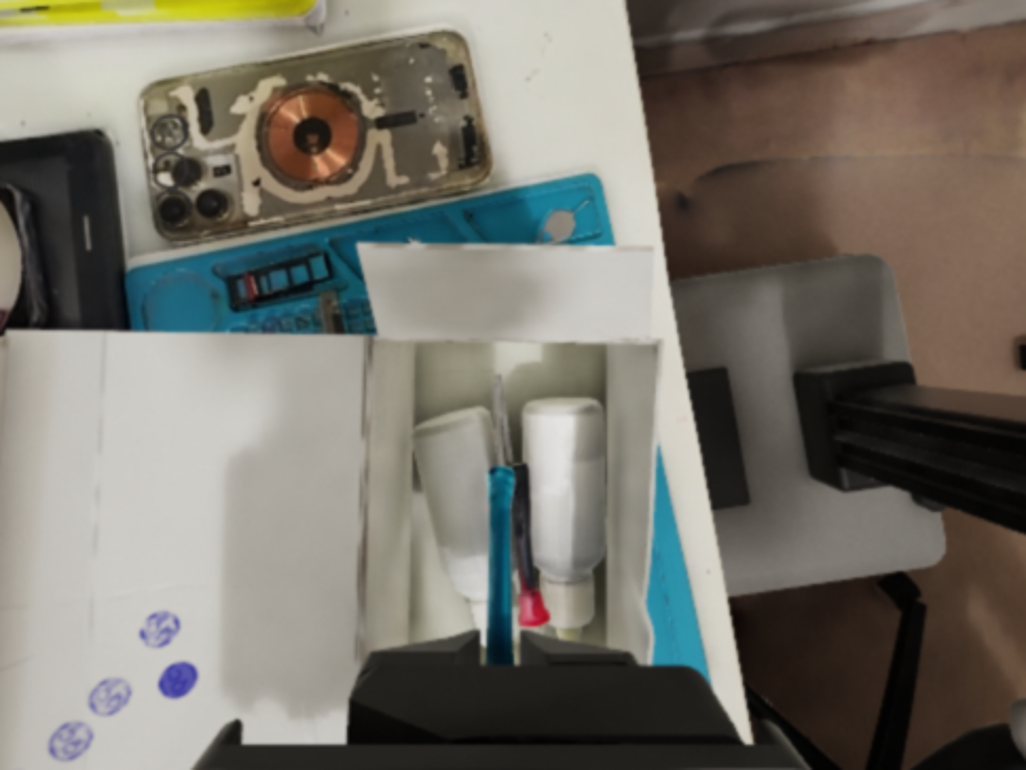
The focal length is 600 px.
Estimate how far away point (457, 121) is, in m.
0.288
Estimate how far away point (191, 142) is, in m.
0.284
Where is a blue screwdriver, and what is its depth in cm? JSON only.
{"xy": [502, 644], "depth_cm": 18.5}
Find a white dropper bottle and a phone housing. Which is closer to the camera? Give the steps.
White dropper bottle: pixel (568, 553), depth ≈ 24.0 cm
Phone housing: pixel (335, 96), depth ≈ 28.6 cm
Depths: 24.0 < 28.6
Closer: white dropper bottle
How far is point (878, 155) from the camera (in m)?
1.098
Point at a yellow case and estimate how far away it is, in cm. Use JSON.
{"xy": [174, 13], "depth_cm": 27.0}
